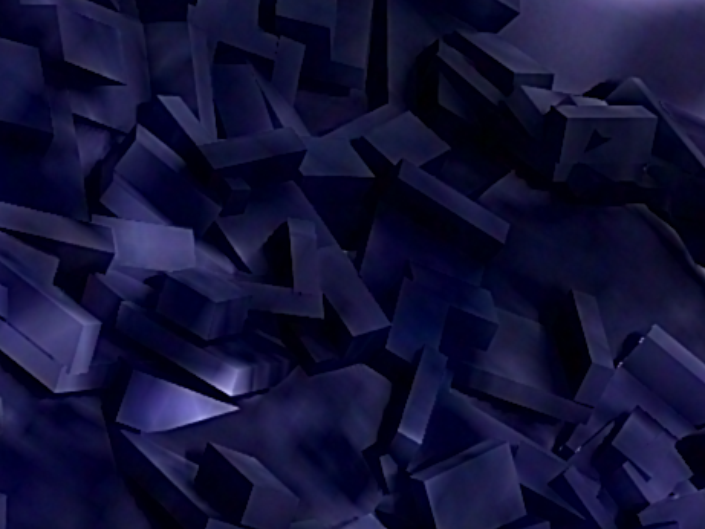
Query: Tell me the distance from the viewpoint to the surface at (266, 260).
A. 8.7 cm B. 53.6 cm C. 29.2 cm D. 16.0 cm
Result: B.
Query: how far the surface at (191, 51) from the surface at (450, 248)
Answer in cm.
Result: 2.6 cm
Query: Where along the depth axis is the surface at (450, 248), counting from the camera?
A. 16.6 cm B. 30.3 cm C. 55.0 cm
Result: C.
